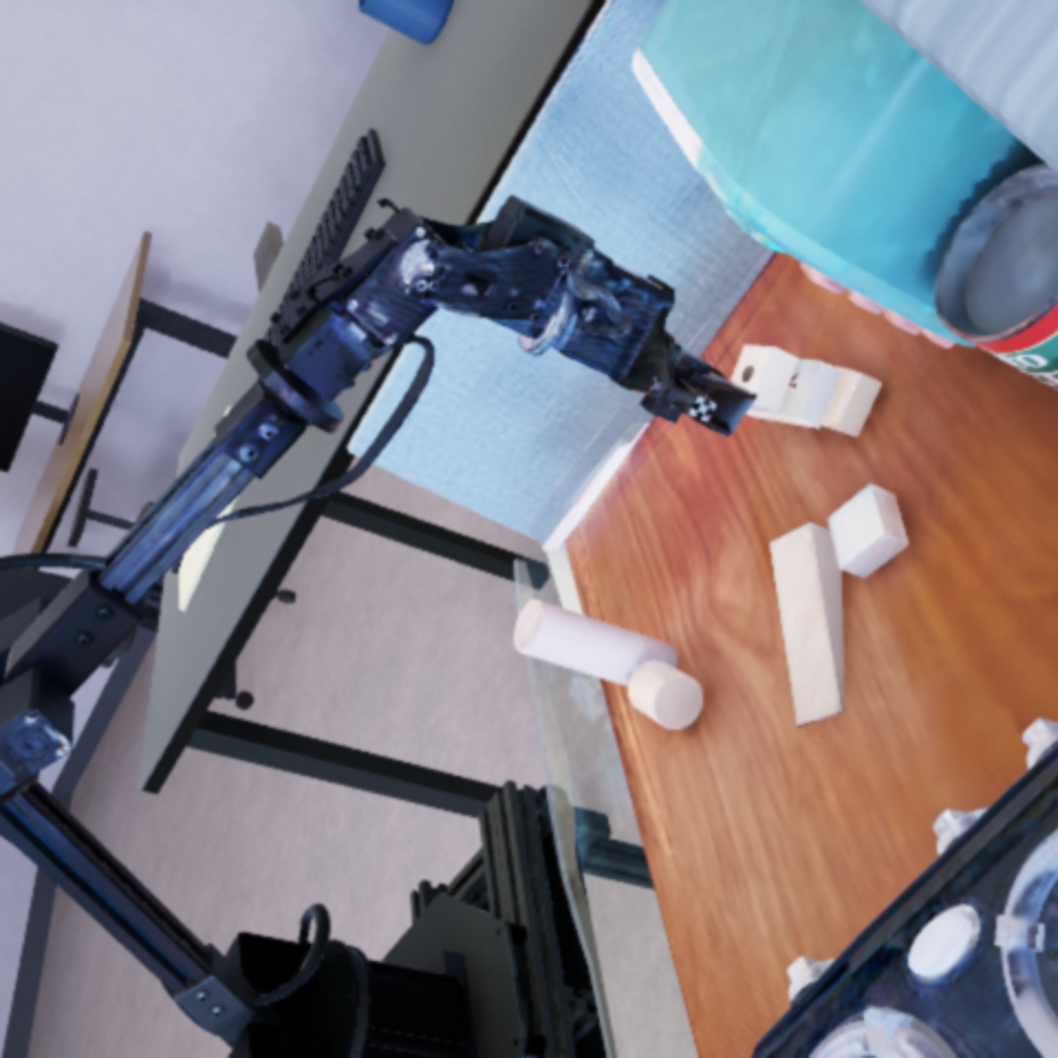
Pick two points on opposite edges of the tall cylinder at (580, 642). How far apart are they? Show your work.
True span ≈ 7.2 cm
Edge pixels: (515, 621), (641, 663)
Span in the image = √((641 - 515)² + (663 - 621)²) = 133 px
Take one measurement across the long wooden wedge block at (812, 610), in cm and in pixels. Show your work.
True span ≈ 9.2 cm
Edge pixels: (800, 527), (829, 716)
Span in the image = √((829 - 800)² + (716 - 527)²) = 191 px
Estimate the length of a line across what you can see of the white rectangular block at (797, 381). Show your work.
True span ≈ 3.3 cm
Edge pixels: (782, 421), (806, 359)
Span in the image = √((806 - 782)² + (421 - 359)²) = 66 px
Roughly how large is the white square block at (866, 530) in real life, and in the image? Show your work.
True span ≈ 3.6 cm
Edge pixels: (835, 554), (898, 507)
Span in the image = √((898 - 835)² + (554 - 507)²) = 79 px
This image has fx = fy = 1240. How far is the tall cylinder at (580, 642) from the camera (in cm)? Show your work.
Depth = focal length · true span / span in the image = 1240 · 7.2 / 133 = 67.1 cm
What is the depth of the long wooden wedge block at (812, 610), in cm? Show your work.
Depth = focal length · true span / span in the image = 1240 · 9.2 / 191 = 59.7 cm
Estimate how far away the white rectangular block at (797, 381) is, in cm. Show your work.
Depth = focal length · true span / span in the image = 1240 · 3.3 / 66 = 62.0 cm
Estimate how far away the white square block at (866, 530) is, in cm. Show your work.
Depth = focal length · true span / span in the image = 1240 · 3.6 / 79 = 56.5 cm
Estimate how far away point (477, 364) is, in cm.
95.3
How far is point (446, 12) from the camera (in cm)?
149.1
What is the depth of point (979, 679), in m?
0.497
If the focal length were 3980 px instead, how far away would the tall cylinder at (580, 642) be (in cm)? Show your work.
Depth = focal length · true span / span in the image = 3980 · 7.2 / 133 = 215.5 cm
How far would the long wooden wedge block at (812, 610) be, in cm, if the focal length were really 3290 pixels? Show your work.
Depth = focal length · true span / span in the image = 3290 · 9.2 / 191 = 158.5 cm
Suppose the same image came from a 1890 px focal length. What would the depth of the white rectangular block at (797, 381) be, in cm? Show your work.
Depth = focal length · true span / span in the image = 1890 · 3.3 / 66 = 94.5 cm
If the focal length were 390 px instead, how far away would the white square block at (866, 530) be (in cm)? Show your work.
Depth = focal length · true span / span in the image = 390 · 3.6 / 79 = 17.8 cm
